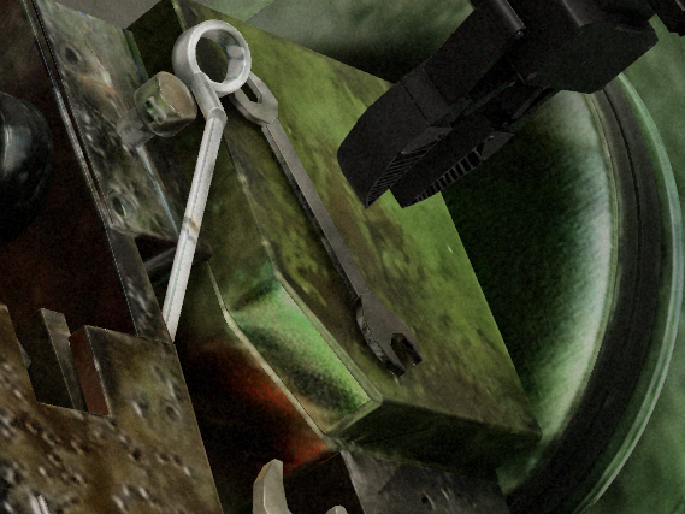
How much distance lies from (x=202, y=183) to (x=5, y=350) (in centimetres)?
18.7

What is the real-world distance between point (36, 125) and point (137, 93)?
0.05 m

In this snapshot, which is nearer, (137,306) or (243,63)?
(137,306)

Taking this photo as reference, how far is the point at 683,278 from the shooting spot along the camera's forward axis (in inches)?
55.38

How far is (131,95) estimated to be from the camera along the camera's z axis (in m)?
1.28

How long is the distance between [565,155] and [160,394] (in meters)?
0.32

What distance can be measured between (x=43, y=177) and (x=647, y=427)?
376mm

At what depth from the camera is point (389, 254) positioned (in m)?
1.33

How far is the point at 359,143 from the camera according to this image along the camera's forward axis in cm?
123.0

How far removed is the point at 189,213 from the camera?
4.036 ft

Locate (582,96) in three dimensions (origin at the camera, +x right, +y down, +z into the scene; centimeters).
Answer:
(12.5, -8.4, 138.2)

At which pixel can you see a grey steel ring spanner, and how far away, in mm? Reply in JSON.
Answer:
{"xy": [182, 58], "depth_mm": 1256}

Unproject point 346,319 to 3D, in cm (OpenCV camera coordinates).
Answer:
(0.2, 3.0, 125.6)

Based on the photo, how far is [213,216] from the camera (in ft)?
4.13

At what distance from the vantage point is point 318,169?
1.32 m

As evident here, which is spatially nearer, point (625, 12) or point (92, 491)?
point (92, 491)

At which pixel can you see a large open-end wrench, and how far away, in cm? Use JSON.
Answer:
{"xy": [270, 509], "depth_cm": 104.1}

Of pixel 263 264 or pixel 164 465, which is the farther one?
pixel 263 264

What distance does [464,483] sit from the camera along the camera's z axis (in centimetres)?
133.3
